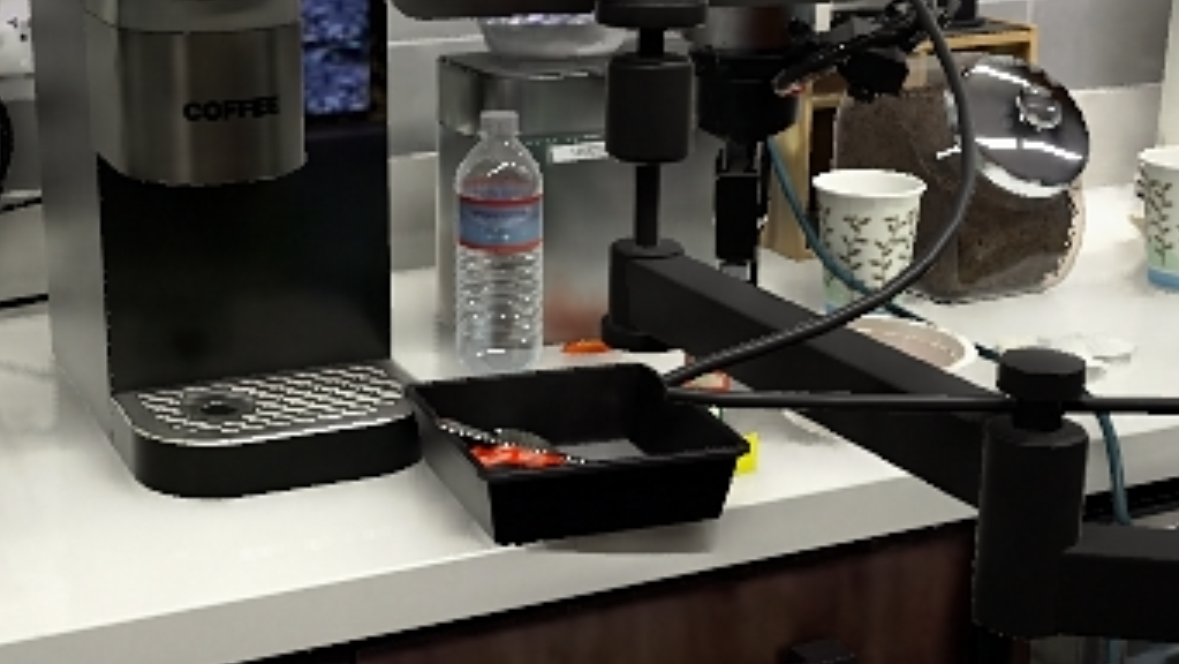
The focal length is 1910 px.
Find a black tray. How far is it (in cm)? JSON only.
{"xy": [634, 485], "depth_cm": 113.2}
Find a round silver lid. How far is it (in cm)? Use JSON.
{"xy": [1025, 112], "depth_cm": 154.4}
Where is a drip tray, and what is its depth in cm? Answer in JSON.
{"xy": [250, 458], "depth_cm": 119.8}
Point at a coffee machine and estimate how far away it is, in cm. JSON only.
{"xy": [257, 81], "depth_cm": 113.7}
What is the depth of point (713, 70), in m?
1.223
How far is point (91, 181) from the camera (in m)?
1.264
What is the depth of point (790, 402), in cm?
49.4
